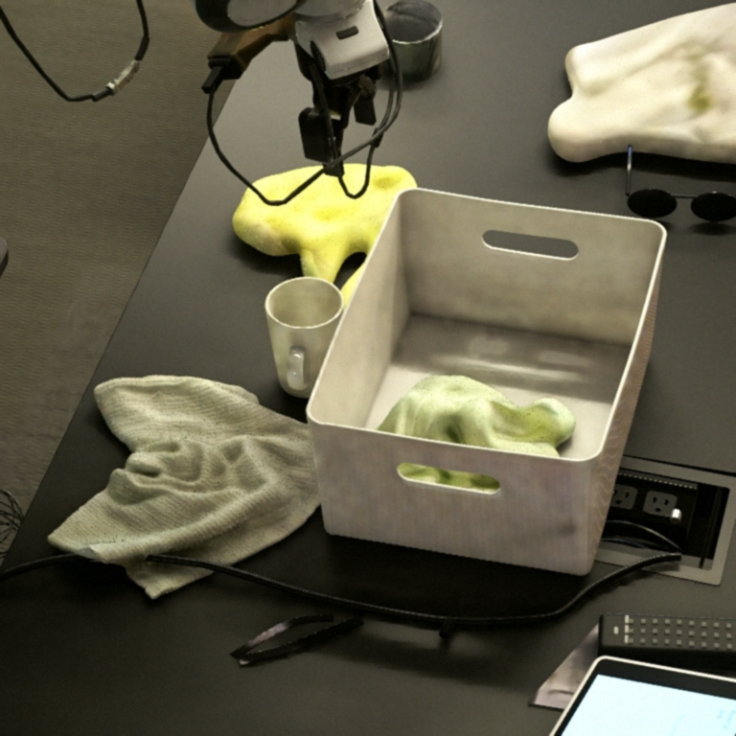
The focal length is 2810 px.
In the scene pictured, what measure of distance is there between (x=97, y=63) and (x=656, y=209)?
172.7 centimetres

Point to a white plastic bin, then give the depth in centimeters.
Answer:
[449, 281], 301.1 centimeters

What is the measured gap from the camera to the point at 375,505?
2.746 metres

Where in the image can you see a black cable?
(316, 596)

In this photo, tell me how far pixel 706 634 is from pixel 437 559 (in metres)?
0.283

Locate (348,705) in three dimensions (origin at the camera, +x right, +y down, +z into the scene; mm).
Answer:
(-18, 317, 2630)

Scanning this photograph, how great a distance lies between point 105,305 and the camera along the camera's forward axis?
4.203 metres

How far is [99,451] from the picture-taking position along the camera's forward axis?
289.4cm

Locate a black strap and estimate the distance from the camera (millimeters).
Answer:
(281, 651), 2678 millimeters

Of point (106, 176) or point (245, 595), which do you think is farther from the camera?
point (106, 176)

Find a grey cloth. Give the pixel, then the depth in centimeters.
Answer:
[241,471], 283.2 centimeters

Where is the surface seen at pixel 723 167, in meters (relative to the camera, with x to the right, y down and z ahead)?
(0.411, -0.232, 3.248)

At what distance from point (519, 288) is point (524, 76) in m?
0.477

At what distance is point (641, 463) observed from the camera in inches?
113.09

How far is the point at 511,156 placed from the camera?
3266 mm

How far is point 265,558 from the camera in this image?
9.109 ft

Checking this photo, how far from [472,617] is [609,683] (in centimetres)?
18.3

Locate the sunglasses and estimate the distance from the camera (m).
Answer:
[720, 206], 3.153 m

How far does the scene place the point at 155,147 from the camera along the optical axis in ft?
14.757

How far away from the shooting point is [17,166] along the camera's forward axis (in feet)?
14.641

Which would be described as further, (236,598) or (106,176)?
(106,176)

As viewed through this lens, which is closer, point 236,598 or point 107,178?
point 236,598
